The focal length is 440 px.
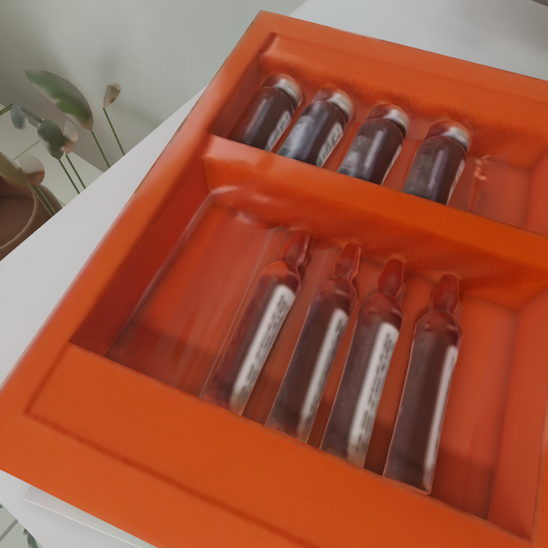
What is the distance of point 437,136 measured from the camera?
0.20 m

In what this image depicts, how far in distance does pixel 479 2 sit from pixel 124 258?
36.2 cm

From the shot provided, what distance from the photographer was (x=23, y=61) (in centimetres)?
112.7

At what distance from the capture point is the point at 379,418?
16.0 centimetres

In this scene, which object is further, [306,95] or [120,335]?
[306,95]

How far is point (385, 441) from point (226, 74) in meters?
0.17

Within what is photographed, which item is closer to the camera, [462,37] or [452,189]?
[452,189]

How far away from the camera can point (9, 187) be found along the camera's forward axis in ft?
2.59

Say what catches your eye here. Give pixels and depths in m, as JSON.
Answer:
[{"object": "glass ampoule", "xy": [288, 419], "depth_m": 0.144}, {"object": "boxed vial", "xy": [374, 166], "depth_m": 0.190}, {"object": "potted plant", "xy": [69, 92], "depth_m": 0.584}]

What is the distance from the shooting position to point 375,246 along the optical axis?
18.3 cm

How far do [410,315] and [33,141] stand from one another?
1573mm

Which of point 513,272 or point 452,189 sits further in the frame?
point 452,189

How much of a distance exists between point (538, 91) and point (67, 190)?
1.37m

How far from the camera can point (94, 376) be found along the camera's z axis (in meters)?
0.14

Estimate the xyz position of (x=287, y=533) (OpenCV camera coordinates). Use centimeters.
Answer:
(0.4, 6.9, 11.7)

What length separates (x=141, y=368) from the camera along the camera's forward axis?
16.7 cm

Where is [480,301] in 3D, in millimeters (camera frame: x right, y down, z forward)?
(86, 12, 183)

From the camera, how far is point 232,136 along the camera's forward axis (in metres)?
0.20
